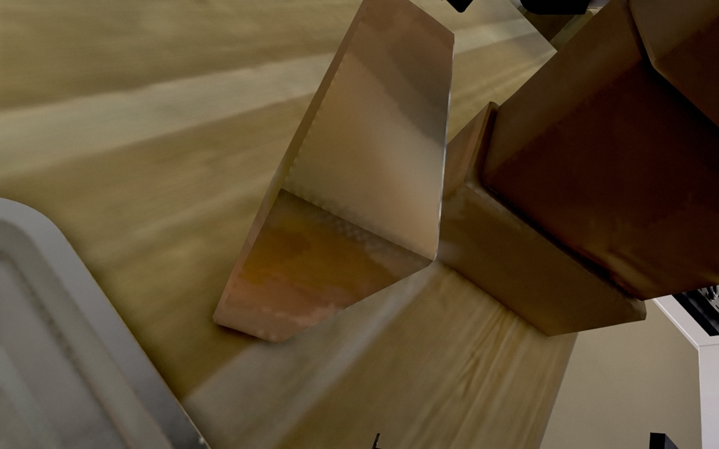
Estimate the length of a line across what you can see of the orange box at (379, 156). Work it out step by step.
True size: about 14.1 cm
Opposite edges: (306, 328), (438, 21)
Size in pixels = sqrt((438 - 306)^2 + (328 - 21)^2) = 334 px
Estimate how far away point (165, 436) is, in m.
0.133
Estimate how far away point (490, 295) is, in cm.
29.0
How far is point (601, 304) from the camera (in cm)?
24.2
